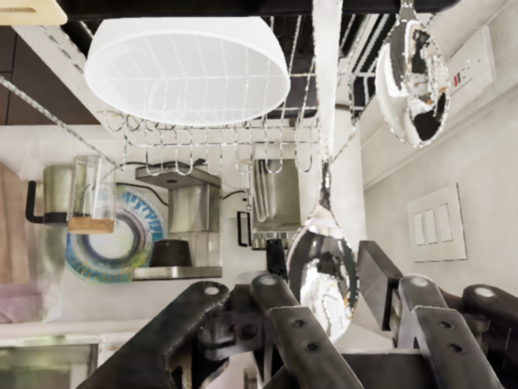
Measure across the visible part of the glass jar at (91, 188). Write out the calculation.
Physical size ≈ 21.0 cm
Edges: (90, 234), (92, 154)
Apparent size = sqrt((92 - 90)^2 + (234 - 154)^2) = 80 px
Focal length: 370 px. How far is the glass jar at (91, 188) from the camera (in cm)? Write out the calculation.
Depth = focal length * physical size / apparent size = 370 * 21.0 / 80 = 97.1 cm
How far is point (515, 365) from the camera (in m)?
0.112
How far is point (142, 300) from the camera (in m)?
1.425
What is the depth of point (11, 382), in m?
1.063
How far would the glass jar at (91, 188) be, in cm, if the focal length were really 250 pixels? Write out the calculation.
Depth = focal length * physical size / apparent size = 250 * 21.0 / 80 = 65.6 cm
